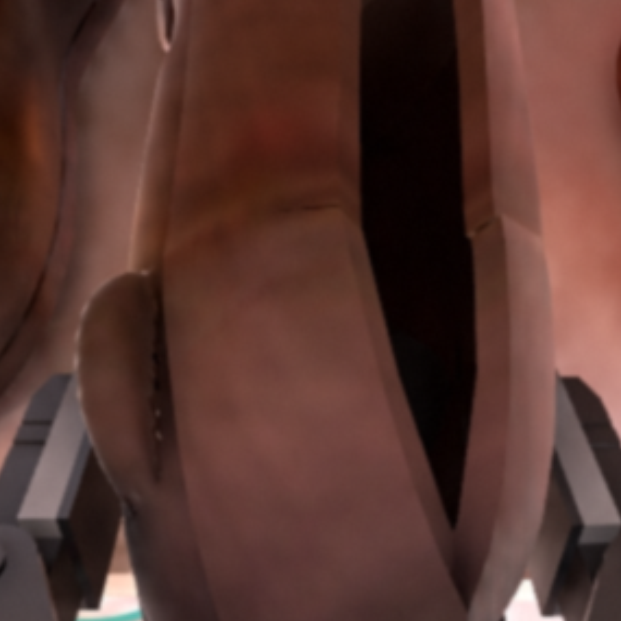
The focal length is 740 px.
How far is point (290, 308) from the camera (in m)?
0.097
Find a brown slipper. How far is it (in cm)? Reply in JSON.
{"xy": [319, 388], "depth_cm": 9.2}
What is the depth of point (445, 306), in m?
0.146
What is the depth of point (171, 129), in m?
0.135
